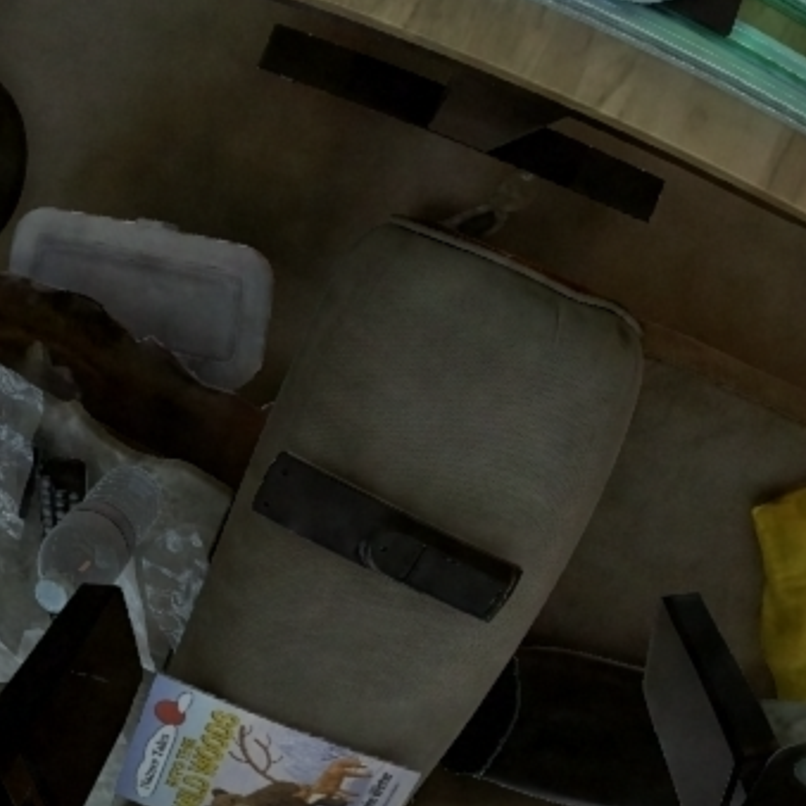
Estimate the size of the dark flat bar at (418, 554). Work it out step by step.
Actual size: about 18.8 cm
Edges: (263, 478), (508, 599)
Size in pixels = sqrt((508 - 263)^2 + (599 - 478)^2) = 273 px
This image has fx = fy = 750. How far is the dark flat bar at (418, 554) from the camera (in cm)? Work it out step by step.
Depth = focal length * actual size / size in pixels = 750 * 18.8 / 273 = 51.6 cm
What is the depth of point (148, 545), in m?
0.655
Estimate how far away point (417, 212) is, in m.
1.200
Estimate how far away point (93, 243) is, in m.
1.030
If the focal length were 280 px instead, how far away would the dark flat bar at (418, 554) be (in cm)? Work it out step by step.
Depth = focal length * actual size / size in pixels = 280 * 18.8 / 273 = 19.3 cm
